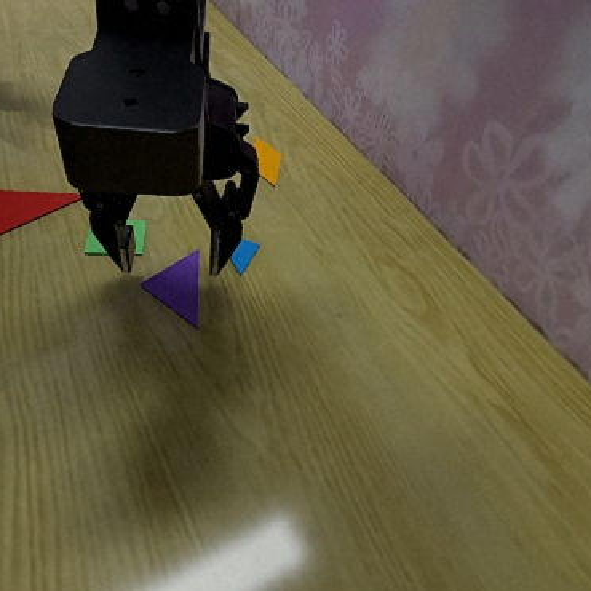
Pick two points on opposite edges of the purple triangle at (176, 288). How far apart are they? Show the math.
Physical span ≈ 4.0 cm
Endpoints: (142, 287), (197, 289)
Span in the image = √((197 − 142)² + (289 − 287)²) = 55 px
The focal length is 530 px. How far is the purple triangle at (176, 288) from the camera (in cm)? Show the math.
Depth = focal length × physical span ÷ span in the image = 530 × 4.0 ÷ 55 = 38.5 cm
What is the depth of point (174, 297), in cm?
38.3
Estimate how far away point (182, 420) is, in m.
0.317
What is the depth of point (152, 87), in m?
0.184
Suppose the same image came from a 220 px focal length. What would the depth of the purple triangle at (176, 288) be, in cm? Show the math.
Depth = focal length × physical span ÷ span in the image = 220 × 4.0 ÷ 55 = 16.0 cm
